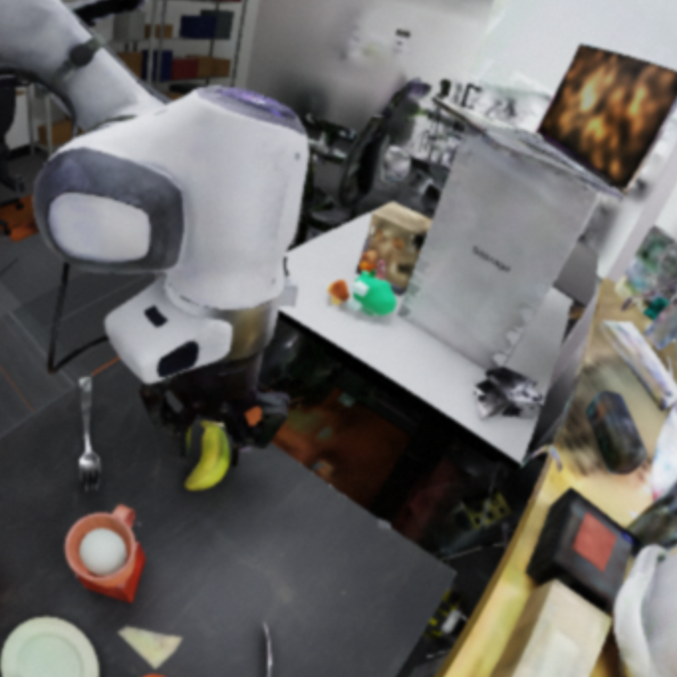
<question>For the log: distance between the grey case at (527, 241) and point (570, 648) (cm)?</question>
<answer>62.2 centimetres</answer>
<question>I want to know how far the pale plate at (64, 668) is from point (145, 527). In cm, please.</question>
<answer>16.8 centimetres</answer>
<question>Of point (60, 469) and the small cardboard box at (535, 650), which one is farther from the camera?</question>
<answer>Point (60, 469)</answer>
